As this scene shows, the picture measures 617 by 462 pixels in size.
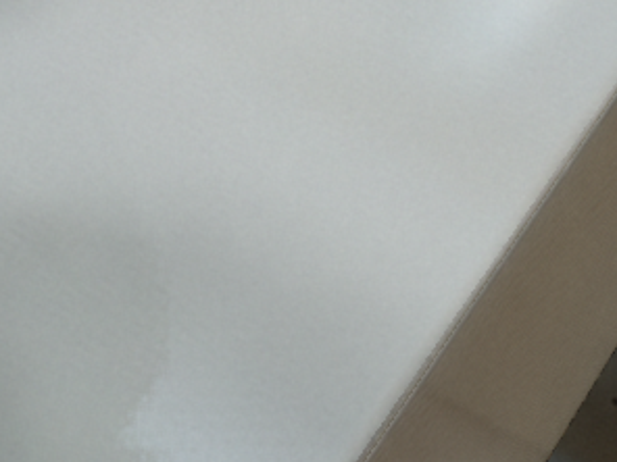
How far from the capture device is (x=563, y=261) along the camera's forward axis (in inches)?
12.41

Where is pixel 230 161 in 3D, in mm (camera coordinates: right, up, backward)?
(-15, 14, -288)

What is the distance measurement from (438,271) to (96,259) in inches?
2.54

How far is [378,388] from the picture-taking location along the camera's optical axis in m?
0.258

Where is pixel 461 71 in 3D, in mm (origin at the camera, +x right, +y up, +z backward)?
(31, 33, -294)

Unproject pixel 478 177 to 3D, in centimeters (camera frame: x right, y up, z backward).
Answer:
(3.3, 1.0, -28.0)

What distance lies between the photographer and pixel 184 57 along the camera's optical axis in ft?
0.995

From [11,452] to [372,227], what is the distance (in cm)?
7.6

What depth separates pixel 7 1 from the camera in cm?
31.6

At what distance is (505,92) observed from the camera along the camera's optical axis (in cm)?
29.0

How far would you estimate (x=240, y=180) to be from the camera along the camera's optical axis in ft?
0.936

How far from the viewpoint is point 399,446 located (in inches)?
10.52

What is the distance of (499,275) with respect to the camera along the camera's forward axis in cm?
27.4

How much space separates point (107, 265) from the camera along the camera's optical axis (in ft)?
0.912
